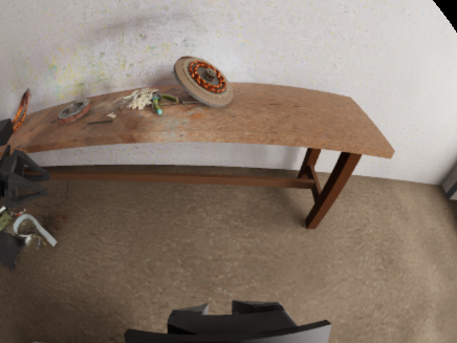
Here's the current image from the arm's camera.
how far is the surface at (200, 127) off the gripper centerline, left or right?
Left by 29 millimetres.
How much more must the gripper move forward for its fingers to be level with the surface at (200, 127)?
303 millimetres.
